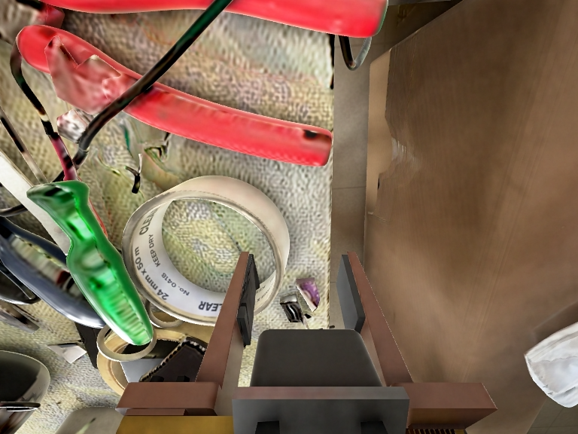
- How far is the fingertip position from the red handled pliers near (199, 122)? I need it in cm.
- Close to 8.7 cm.
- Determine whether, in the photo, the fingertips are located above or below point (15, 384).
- In the photo, the fingertips are above point (15, 384).
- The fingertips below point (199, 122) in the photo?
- Yes.
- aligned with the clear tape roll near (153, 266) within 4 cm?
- no
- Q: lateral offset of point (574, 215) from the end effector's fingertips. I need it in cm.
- Roughly 38.6 cm right for point (574, 215).
